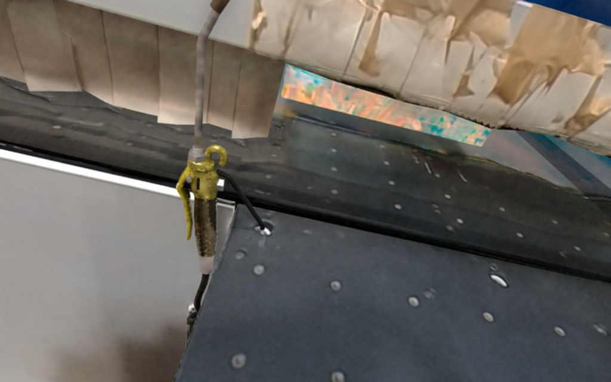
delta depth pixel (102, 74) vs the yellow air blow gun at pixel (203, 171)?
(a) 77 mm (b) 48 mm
(a)
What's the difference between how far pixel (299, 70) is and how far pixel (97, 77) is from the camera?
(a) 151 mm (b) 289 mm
(a)
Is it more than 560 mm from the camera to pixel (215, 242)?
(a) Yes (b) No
(b)
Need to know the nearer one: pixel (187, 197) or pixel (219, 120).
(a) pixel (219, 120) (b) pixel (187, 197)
(b)
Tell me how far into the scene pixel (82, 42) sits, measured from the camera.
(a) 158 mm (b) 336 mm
(b)
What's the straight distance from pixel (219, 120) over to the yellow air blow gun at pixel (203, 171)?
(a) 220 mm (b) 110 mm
(b)
